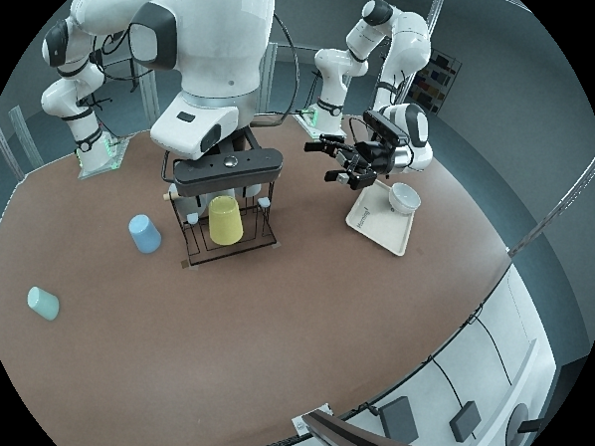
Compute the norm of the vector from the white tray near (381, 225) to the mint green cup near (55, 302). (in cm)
approx. 100.7 centimetres
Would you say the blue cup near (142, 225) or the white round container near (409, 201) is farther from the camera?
the white round container
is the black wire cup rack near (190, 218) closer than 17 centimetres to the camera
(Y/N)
N
